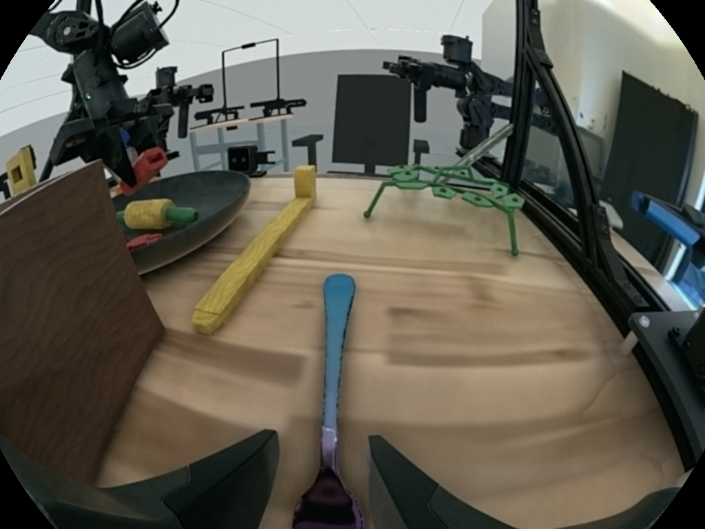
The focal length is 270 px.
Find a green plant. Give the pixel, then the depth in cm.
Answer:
(487, 202), 21.7 cm

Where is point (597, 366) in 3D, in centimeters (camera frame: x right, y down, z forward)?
(15.0, 6.3, 11.2)

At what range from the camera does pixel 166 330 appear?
0.139 m

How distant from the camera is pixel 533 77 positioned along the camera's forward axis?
0.256 m

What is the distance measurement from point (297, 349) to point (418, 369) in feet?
0.206

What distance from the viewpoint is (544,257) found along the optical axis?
217 mm

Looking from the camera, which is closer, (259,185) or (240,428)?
(240,428)

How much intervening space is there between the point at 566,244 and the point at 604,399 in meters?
0.169

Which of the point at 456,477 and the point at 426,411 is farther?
the point at 426,411

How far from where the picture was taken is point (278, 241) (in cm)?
22.0

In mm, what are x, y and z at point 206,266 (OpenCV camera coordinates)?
(-117, 2, 199)

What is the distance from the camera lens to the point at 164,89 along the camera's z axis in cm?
46.6

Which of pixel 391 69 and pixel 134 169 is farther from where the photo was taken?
pixel 391 69

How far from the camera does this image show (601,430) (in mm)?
79

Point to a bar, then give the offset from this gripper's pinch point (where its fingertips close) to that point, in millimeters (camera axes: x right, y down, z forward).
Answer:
[202,319], offset (-76, -27, 66)

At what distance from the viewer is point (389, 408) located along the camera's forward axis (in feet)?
0.355

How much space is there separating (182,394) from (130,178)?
25.9cm

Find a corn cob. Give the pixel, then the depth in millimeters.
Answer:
(153, 220), 229 millimeters

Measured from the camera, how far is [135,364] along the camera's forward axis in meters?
0.106

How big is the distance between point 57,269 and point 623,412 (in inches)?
10.91
